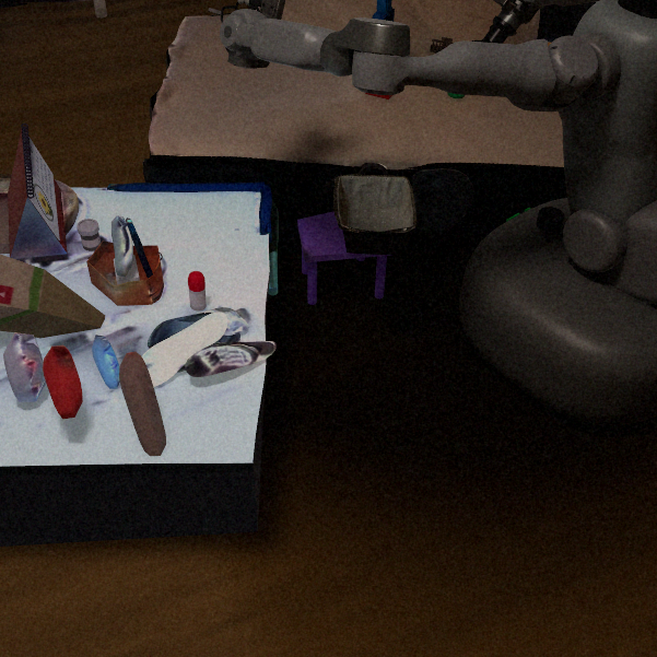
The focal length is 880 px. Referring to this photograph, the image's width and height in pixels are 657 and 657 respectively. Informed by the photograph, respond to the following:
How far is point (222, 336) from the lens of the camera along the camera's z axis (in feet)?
5.665

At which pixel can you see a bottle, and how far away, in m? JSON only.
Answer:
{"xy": [199, 304], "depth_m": 1.785}

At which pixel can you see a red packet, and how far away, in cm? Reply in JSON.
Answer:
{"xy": [62, 378], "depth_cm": 146.7}

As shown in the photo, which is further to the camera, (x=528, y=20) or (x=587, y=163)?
(x=528, y=20)

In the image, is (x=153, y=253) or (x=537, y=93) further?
(x=153, y=253)

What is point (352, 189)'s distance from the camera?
2201 millimetres

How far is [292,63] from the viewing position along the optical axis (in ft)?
5.049

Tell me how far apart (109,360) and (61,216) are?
1.686 ft

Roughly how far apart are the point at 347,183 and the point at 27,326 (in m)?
0.882

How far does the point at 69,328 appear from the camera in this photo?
171.6 cm

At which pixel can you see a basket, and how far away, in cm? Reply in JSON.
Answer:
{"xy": [378, 209], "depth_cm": 222.8}

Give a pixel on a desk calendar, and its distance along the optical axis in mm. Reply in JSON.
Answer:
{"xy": [44, 212], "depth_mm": 1836}

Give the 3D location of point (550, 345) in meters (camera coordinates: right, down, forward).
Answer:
(0.460, 0.036, 1.823)

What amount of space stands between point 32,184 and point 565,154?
1094 millimetres

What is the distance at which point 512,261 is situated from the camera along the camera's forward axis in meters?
1.952

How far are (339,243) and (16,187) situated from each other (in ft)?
2.443

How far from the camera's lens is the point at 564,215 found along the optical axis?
2031 millimetres

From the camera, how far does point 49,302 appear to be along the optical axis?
1688 millimetres

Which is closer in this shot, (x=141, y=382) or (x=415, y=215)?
(x=141, y=382)

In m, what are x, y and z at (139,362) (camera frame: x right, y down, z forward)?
(-0.330, 0.059, 1.534)

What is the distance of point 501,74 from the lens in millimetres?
1487
